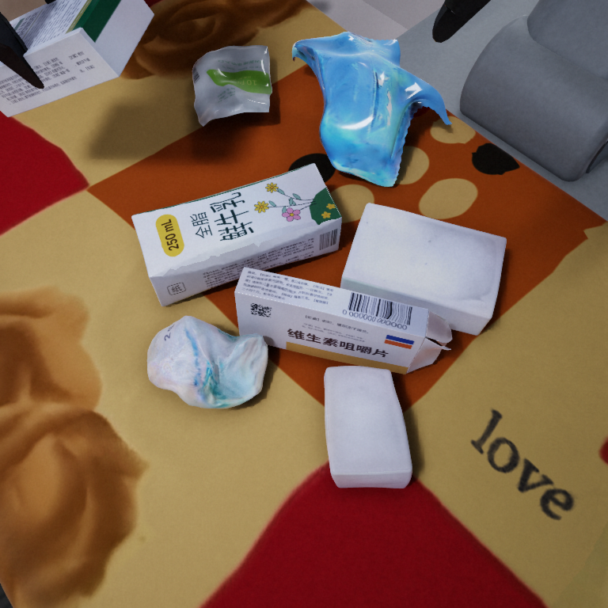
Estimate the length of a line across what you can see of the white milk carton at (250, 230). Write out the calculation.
Real size ~ 12.2 cm
Edges: (144, 261), (336, 206)
Size in pixels = sqrt((336 - 144)**2 + (261 - 206)**2) = 200 px
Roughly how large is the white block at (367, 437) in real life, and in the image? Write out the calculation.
Real size ~ 6.3 cm
Edges: (362, 366), (371, 486)
Size in pixels = sqrt((371 - 362)**2 + (486 - 366)**2) = 120 px
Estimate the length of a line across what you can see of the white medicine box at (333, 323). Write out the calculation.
Real size ~ 11.9 cm
Edges: (236, 301), (447, 349)
Size in pixels = sqrt((447 - 236)**2 + (349 - 301)**2) = 216 px
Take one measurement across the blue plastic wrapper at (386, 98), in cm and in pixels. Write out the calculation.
Real size ~ 8.8 cm
Edges: (320, 121), (430, 84)
Size in pixels = sqrt((430 - 320)**2 + (121 - 84)**2) = 116 px
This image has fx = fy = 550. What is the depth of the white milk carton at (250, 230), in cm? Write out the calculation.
Distance from the camera = focal length * real size / size in pixels = 550 * 12.2 / 200 = 33.5 cm
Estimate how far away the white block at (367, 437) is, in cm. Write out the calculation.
Distance from the camera = focal length * real size / size in pixels = 550 * 6.3 / 120 = 28.9 cm
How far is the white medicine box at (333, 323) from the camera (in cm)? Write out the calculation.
Distance from the camera = focal length * real size / size in pixels = 550 * 11.9 / 216 = 30.3 cm
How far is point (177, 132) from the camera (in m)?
0.430
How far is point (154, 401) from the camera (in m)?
0.330
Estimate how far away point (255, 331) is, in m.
0.334
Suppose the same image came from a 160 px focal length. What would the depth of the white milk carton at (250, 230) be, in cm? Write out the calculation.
Distance from the camera = focal length * real size / size in pixels = 160 * 12.2 / 200 = 9.8 cm
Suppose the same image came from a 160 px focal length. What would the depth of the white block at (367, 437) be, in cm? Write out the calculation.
Distance from the camera = focal length * real size / size in pixels = 160 * 6.3 / 120 = 8.4 cm
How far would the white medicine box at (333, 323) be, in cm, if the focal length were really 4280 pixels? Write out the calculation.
Distance from the camera = focal length * real size / size in pixels = 4280 * 11.9 / 216 = 235.8 cm
